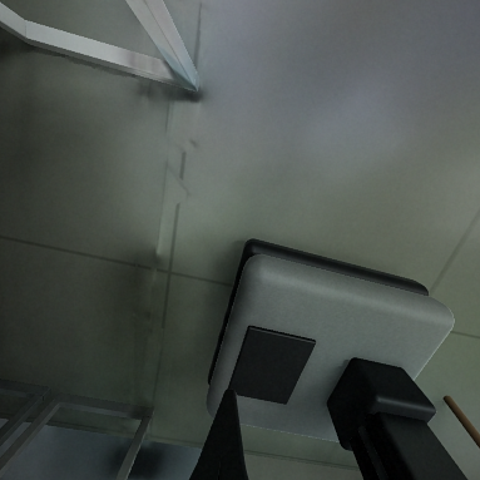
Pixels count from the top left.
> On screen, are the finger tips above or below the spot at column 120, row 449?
above
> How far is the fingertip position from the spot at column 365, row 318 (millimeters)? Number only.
387
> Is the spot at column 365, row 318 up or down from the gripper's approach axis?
down
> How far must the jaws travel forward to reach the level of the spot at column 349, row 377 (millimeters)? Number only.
225
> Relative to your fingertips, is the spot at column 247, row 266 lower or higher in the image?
higher
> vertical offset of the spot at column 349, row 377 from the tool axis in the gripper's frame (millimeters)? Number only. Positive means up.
-302
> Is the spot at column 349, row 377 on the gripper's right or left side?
right
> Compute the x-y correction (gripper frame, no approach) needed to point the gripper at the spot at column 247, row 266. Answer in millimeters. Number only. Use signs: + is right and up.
(+7, -64)
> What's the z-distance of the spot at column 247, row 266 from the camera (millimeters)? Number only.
377
